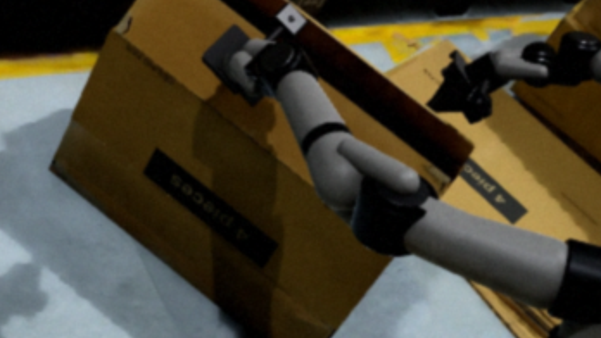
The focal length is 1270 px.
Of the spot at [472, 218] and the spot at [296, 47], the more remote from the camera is the spot at [296, 47].
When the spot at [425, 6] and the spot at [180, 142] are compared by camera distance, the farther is the spot at [425, 6].
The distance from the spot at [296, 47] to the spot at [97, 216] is 2.1 ft.
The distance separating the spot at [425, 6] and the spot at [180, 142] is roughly 3.8 ft.
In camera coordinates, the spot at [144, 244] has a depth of 6.8 ft.
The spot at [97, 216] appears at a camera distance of 6.8 ft.
